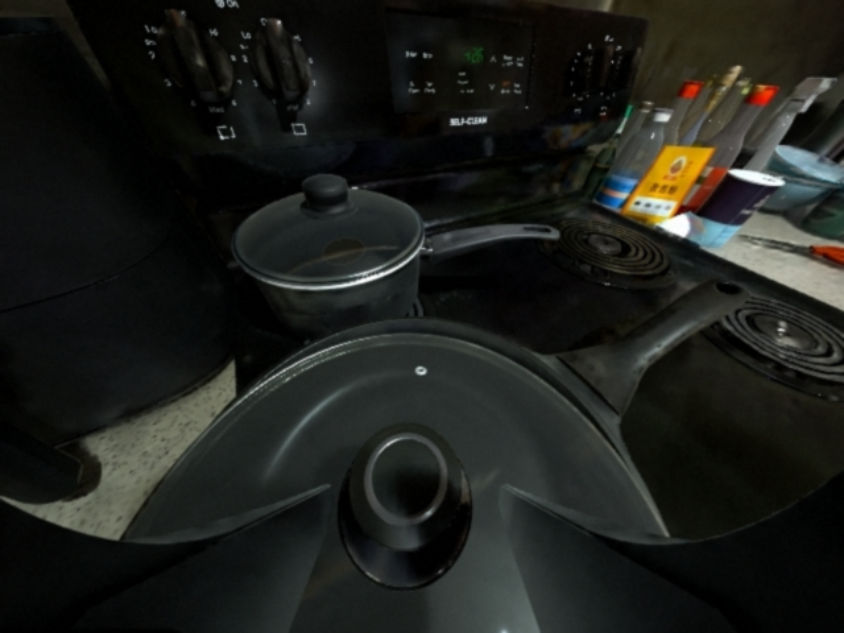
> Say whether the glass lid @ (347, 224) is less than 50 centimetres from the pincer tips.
Yes.
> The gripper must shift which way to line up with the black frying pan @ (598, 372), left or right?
Right.
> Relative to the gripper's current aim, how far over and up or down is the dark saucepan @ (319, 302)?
Left: 9.0 centimetres, then up: 5.4 centimetres.
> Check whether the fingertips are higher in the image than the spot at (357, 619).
Yes.
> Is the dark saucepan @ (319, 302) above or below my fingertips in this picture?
Above.
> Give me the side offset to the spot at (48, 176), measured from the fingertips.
Left: 23.9 centimetres.
